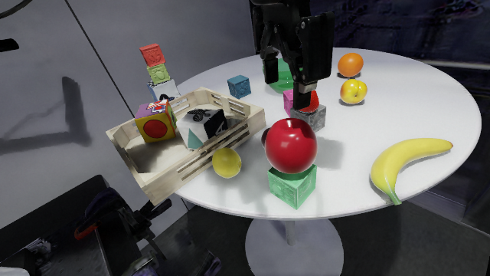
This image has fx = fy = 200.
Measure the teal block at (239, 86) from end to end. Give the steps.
Real span ~ 7.6 cm
Edges: (237, 76), (242, 97)
Span in pixels = sqrt((242 - 237)**2 + (97 - 76)**2) = 22 px
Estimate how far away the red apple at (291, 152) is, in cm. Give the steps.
Real span ~ 7.8 cm
Edges: (291, 118), (291, 174)
Span in pixels = 174 - 118 = 56 px
Distance = focal length * real span / span in pixels = 200 * 7.8 / 56 = 27.9 cm
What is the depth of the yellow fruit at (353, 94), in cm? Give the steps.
Real span ~ 5.9 cm
Edges: (353, 79), (353, 103)
Span in pixels = 103 - 79 = 24 px
Distance = focal length * real span / span in pixels = 200 * 5.9 / 24 = 49.2 cm
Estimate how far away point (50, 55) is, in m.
0.792
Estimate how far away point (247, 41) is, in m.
1.444
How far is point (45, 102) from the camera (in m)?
0.828
